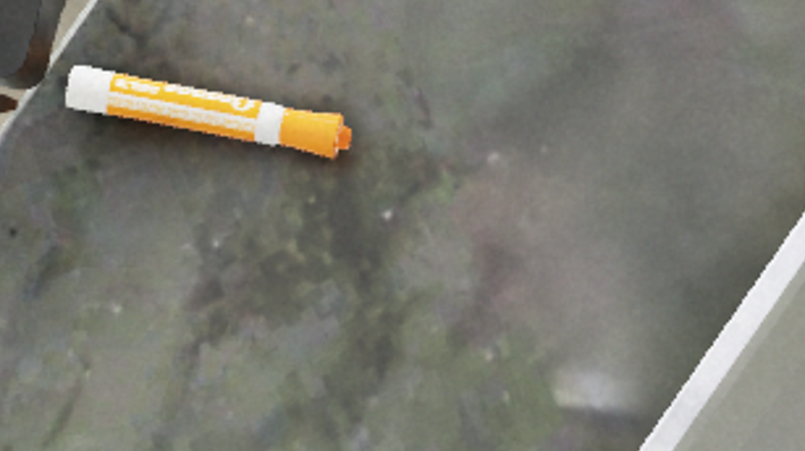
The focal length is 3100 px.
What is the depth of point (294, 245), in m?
1.291
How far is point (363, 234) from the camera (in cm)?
128.8
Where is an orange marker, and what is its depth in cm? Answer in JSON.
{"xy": [142, 106], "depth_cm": 128.8}
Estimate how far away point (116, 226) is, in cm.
130.0
